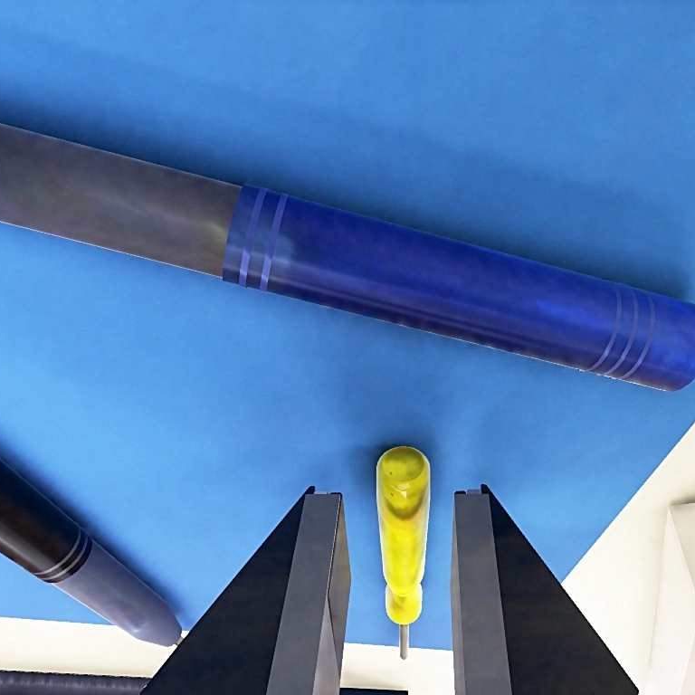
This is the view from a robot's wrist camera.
what is distance of the black precision screwdriver at 60,561 to the camera
(Unit: cm)

12.9

I want to know the distance between the gripper fingertips and the spot at 160,283. (Unit: cm)

6.2

Please estimate how far the spot at 15,454 lies ahead of the gripper tips along its pointing axis. (Unit: cm)

1.3

how far left or right do the fingers have to go to be in line with the black precision screwdriver at 60,561
(Unit: cm) Positive means left.

+7.0

Quick one: lateral offset from the jaws to the spot at 15,454 in cm? Positive means left.

+7.3

